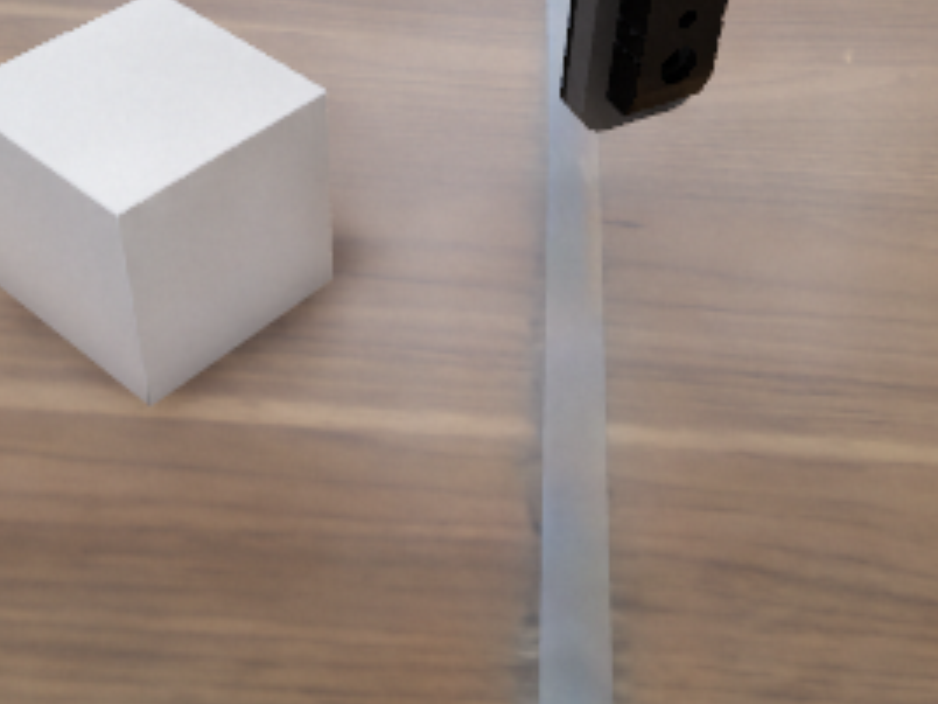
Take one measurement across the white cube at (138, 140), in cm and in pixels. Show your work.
Real size ≈ 9.2 cm
Edges: (83, 25), (237, 344)
Size in the image = √((237 − 83)² + (344 − 25)²) = 354 px
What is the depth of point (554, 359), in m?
0.37
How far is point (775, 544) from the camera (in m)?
0.33
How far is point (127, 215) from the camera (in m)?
0.31
